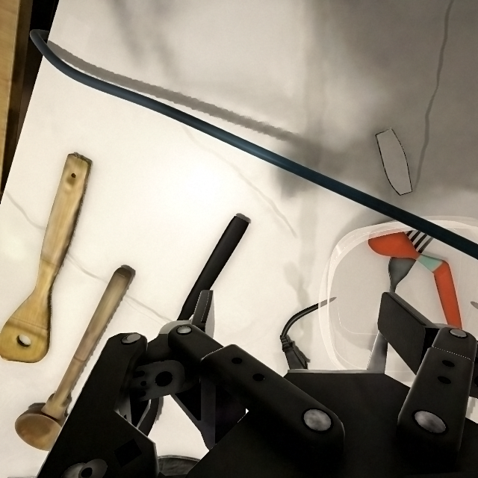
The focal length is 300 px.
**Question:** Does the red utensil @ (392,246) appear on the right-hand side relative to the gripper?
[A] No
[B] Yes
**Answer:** B

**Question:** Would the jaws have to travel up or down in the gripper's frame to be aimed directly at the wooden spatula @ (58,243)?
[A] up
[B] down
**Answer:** B

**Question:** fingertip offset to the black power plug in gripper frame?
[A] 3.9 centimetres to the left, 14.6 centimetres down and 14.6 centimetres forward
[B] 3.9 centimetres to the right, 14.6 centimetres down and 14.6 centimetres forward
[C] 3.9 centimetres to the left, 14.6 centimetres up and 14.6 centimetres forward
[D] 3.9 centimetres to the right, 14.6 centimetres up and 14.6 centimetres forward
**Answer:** B

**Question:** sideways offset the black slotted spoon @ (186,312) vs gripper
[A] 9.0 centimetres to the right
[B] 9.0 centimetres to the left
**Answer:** B

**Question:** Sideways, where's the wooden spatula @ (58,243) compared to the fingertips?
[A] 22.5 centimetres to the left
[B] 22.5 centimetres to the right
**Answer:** A

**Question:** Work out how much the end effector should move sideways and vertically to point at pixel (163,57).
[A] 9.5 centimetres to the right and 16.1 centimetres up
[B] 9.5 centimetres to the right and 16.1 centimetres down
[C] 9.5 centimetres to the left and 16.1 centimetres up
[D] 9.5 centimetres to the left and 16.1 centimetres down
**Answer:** C

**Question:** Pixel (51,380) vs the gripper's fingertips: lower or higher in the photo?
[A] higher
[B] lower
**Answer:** B

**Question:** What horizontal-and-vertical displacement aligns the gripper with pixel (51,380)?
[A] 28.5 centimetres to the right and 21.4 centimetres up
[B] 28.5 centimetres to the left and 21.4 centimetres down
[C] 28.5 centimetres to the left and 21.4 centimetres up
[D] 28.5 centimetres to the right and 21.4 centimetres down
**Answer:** B

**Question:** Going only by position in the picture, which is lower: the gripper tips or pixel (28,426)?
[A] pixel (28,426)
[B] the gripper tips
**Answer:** A

